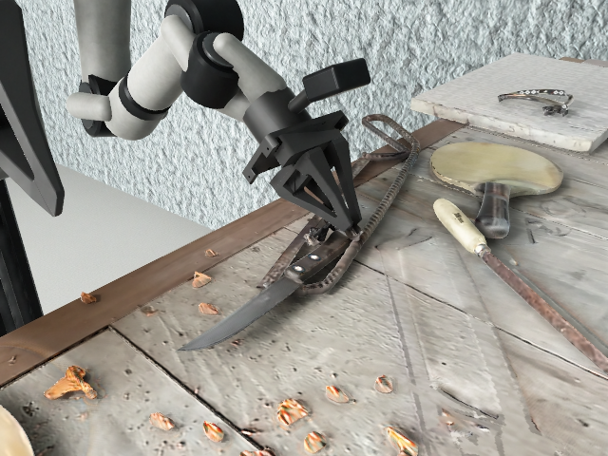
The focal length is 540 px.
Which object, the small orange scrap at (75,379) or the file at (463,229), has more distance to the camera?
file
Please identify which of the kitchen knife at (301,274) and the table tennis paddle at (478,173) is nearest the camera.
kitchen knife
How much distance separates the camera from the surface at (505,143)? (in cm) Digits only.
76
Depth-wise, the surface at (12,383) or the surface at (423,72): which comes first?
surface at (12,383)
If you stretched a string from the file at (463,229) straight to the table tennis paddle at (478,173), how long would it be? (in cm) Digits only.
15
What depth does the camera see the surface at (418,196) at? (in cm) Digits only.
62
